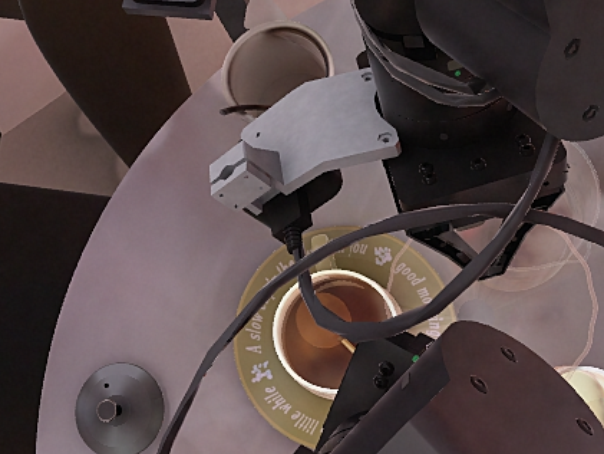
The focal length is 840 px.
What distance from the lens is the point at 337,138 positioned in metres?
0.341

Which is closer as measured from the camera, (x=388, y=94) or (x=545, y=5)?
(x=545, y=5)

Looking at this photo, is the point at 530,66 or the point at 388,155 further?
the point at 388,155

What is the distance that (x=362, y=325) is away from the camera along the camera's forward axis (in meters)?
0.290

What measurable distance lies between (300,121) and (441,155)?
0.210ft

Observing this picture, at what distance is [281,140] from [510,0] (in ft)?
0.518

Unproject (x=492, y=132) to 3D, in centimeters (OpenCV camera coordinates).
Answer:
(7.5, -3.7, 33.0)

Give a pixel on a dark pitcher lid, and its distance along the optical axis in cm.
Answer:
[115,394], 65.6 cm

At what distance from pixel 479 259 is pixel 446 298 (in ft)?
0.054

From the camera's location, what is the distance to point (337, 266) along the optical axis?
646mm

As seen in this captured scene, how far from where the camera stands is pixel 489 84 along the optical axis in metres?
0.244

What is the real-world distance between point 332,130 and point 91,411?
1.331ft

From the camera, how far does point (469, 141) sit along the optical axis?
32.9cm

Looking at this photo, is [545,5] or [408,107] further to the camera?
[408,107]

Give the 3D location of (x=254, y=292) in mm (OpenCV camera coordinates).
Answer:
(-37, 50, 645)

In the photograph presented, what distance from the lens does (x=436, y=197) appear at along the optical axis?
0.318 meters

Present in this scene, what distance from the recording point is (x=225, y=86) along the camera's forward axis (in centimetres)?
61.5

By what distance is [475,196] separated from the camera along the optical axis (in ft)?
1.046
